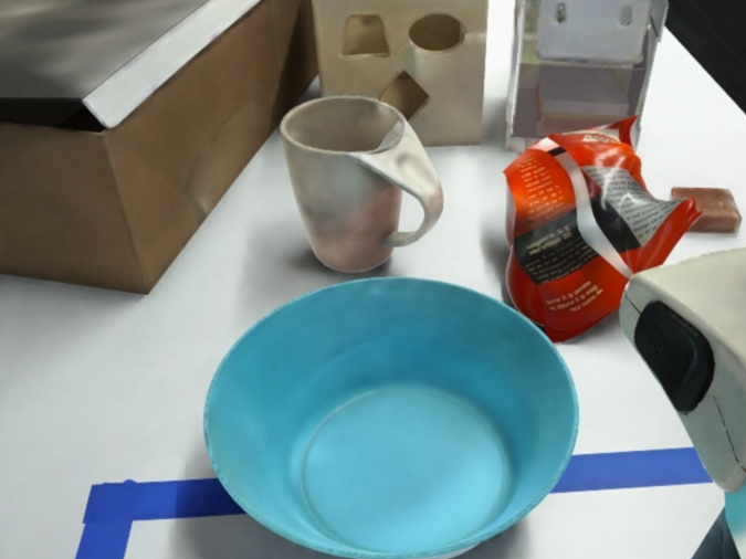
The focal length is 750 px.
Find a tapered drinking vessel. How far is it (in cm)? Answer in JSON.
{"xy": [363, 144], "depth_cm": 53.8}
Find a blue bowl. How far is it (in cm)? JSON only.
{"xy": [391, 377], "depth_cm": 44.4}
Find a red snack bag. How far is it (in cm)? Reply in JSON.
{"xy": [566, 255], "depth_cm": 48.9}
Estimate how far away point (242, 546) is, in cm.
37.0
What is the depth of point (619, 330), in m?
0.490
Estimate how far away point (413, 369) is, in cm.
44.2
